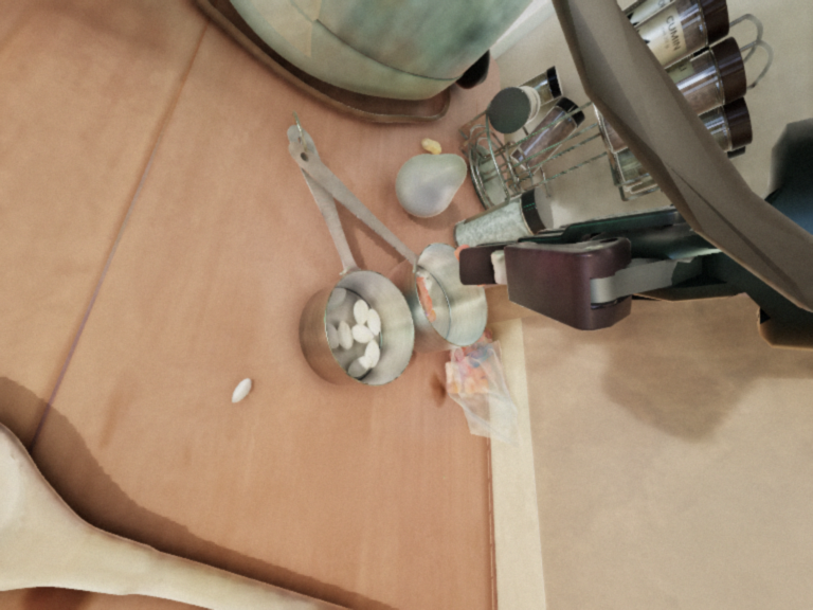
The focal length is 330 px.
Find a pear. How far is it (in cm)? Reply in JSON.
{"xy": [435, 184], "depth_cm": 26.0}
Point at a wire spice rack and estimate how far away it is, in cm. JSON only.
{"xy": [492, 196], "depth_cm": 43.4}
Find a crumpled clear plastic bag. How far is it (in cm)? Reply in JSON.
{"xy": [483, 399], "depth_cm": 26.0}
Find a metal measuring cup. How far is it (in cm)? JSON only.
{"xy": [312, 335], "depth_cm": 18.4}
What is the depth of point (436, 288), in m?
0.300
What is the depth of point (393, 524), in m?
0.219
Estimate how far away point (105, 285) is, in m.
0.138
